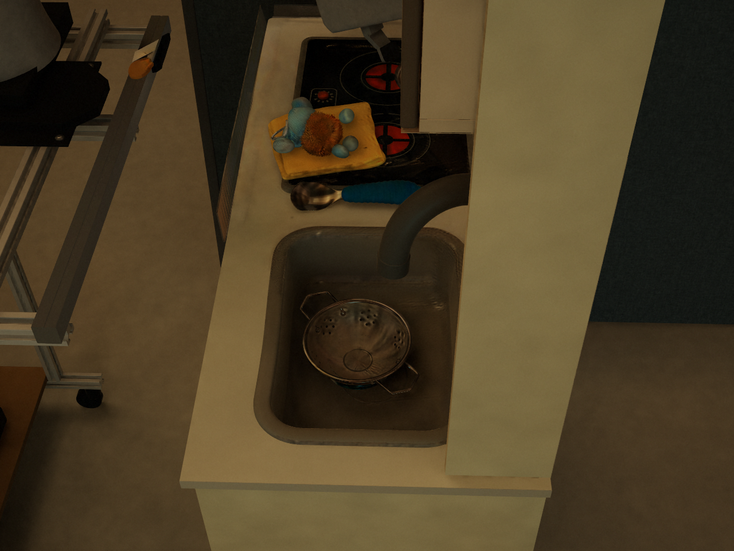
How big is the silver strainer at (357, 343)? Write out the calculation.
True size ~ 9.9 cm
Edges: (302, 333), (409, 353)
Size in the image = sqrt((409 - 302)**2 + (353 - 333)**2) = 109 px
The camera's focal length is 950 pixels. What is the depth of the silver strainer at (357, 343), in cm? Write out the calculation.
Distance from the camera = focal length * true size / size in the image = 950 * 9.9 / 109 = 86.3 cm
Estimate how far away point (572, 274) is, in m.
0.56
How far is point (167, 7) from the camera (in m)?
2.50
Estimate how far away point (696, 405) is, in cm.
159.2
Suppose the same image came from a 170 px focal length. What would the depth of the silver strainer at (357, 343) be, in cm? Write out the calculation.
Distance from the camera = focal length * true size / size in the image = 170 * 9.9 / 109 = 15.4 cm
